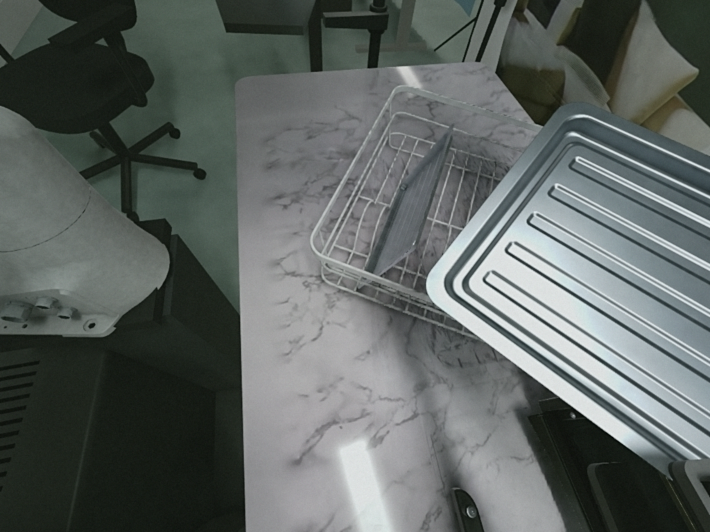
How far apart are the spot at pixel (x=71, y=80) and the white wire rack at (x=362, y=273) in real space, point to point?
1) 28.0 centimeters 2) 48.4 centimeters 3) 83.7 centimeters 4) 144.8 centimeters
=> 4
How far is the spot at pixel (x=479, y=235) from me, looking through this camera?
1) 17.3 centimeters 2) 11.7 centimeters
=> 1
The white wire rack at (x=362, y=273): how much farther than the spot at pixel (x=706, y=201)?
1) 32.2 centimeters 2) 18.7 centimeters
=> 2
